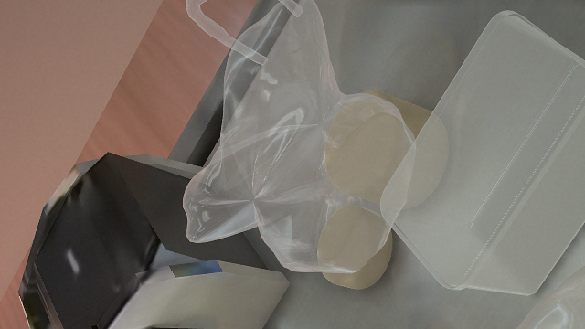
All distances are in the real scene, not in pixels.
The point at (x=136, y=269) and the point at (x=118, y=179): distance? 10.5 cm
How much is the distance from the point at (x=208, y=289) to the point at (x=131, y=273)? 6.2 cm
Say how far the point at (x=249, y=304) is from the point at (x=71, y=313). 14.9 cm
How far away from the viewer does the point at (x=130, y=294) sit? 91.4 cm
